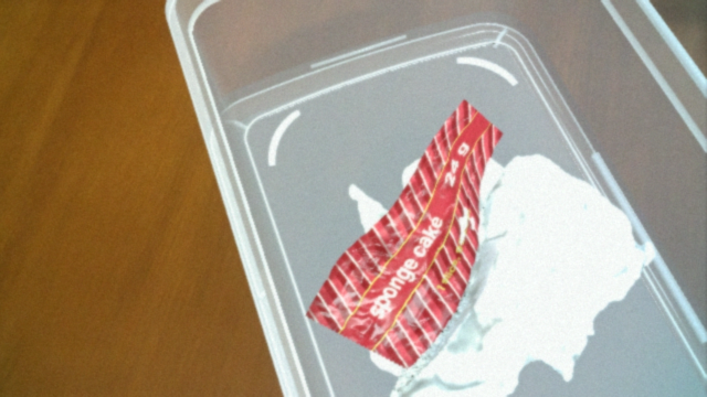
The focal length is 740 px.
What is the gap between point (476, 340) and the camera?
32.0 centimetres

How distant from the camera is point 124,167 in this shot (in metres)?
0.400

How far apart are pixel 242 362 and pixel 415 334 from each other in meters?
0.086

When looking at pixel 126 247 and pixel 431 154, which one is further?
pixel 126 247

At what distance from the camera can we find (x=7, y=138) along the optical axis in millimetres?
413

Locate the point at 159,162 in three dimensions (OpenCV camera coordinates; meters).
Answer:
(-0.105, -0.020, 0.400)

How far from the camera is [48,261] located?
37.7 cm

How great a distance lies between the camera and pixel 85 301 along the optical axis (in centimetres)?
36.6

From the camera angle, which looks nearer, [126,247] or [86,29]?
[126,247]

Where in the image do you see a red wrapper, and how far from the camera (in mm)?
(370, 306), 324 mm

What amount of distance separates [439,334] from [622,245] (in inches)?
3.67

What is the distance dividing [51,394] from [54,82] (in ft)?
0.600

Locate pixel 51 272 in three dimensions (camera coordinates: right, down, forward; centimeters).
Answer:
(-15.3, 3.8, 37.4)

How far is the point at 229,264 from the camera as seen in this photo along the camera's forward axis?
371mm

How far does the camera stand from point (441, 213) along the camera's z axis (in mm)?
337

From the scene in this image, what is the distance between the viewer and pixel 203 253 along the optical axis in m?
0.375

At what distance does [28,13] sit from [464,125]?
283mm

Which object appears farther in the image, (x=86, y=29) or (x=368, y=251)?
(x=86, y=29)
